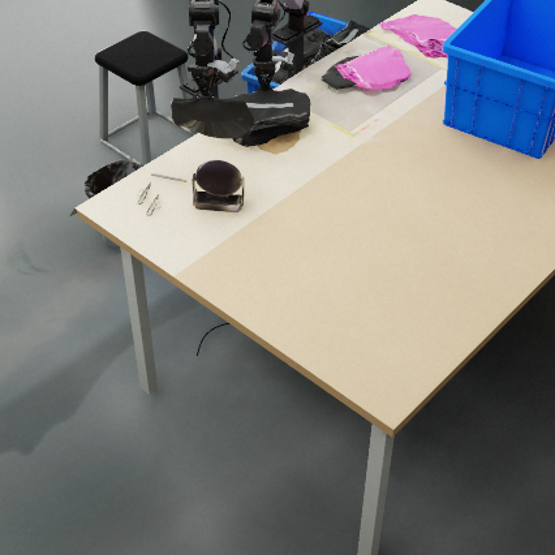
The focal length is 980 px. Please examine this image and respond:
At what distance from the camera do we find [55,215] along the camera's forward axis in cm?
404.2

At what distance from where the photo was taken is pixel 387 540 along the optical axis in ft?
9.830

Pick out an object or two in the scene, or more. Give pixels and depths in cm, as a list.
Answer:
- blue crate (513, 54): 351.7 cm
- padded stool (150, 63): 403.5 cm

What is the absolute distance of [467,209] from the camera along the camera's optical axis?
2.949m

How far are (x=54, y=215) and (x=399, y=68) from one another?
5.090 ft

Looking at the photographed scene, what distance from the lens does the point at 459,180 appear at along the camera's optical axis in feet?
9.992

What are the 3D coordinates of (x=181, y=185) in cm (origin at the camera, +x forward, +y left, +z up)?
(302.2, 29.5, 28.3)

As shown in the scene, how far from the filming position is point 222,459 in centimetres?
320.2

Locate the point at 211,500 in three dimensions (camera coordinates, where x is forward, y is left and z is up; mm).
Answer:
(3093, 204, -694)

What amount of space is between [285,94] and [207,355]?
0.969m

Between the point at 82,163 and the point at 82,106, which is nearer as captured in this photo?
the point at 82,163

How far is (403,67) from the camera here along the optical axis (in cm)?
345.8

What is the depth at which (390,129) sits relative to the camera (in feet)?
10.610

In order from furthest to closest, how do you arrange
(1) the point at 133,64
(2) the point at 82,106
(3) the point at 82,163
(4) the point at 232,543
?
(2) the point at 82,106 → (3) the point at 82,163 → (1) the point at 133,64 → (4) the point at 232,543

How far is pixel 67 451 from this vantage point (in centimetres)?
322.4

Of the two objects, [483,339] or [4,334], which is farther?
[4,334]

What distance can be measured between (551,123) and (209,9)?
1.124 m

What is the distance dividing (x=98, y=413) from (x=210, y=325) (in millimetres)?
534
